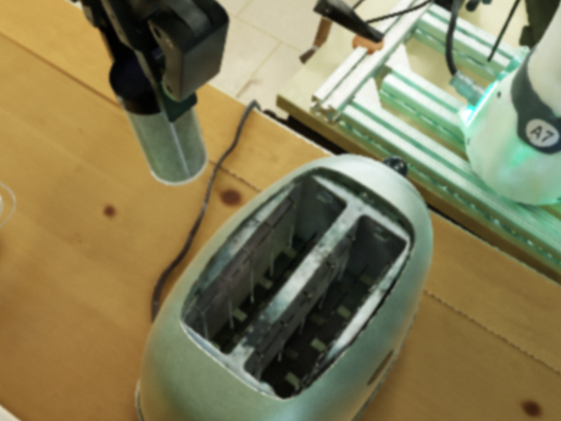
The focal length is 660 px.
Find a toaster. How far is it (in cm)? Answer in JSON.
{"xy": [243, 321], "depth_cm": 52.0}
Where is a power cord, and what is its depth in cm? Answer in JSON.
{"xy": [158, 283], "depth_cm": 62.1}
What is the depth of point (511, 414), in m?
0.594
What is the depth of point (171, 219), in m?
0.663
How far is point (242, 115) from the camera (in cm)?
69.2
